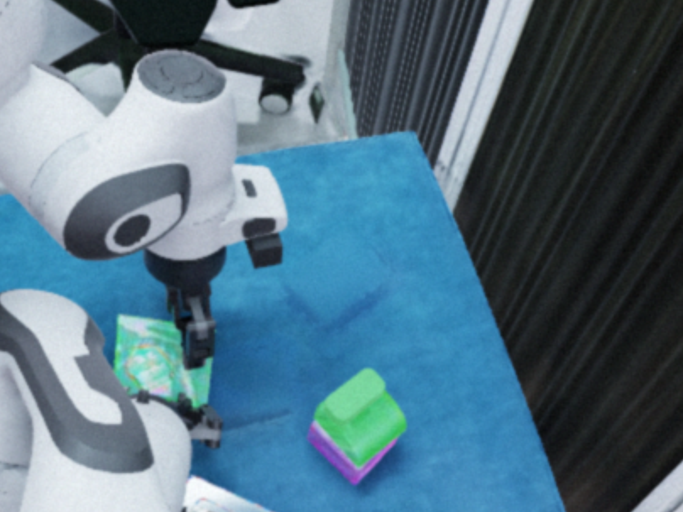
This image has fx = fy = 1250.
From where this photo was taken, how far away is the green toy block at (x=364, y=418)? Answer: Roughly 1151mm
Is the purple box at (x=342, y=465) nearer than 2400mm to the camera or not? Write 1 for yes and 0 for no. Answer: 1
Depth to the spot at pixel (x=232, y=345), please. Answer: Roughly 1243mm
As seen in the photo, which lies farther from the camera: the spot at pixel (x=376, y=401) or the spot at pixel (x=44, y=222)? Answer: The spot at pixel (x=376, y=401)
Estimate the distance from the camera to the spot at pixel (x=423, y=423). Answer: Roughly 1231mm
Estimate how far from the lens the spot at pixel (x=349, y=396) is. Answer: Roughly 1143mm
how about the spot at pixel (x=399, y=142), is it farther than 1000mm from the camera
Write 1 for yes and 0 for no. Answer: 1
